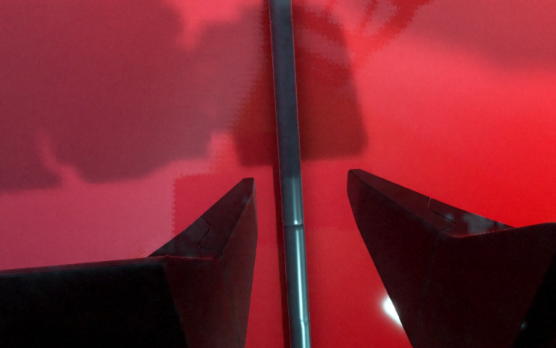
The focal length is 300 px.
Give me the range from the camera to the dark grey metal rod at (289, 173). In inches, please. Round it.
6

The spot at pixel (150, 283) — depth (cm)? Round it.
4

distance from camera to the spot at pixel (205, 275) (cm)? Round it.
5

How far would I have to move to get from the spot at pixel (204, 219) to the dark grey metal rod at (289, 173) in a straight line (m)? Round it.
0.08

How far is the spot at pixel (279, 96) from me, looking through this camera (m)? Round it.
0.14

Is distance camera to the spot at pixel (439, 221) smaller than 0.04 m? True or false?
False

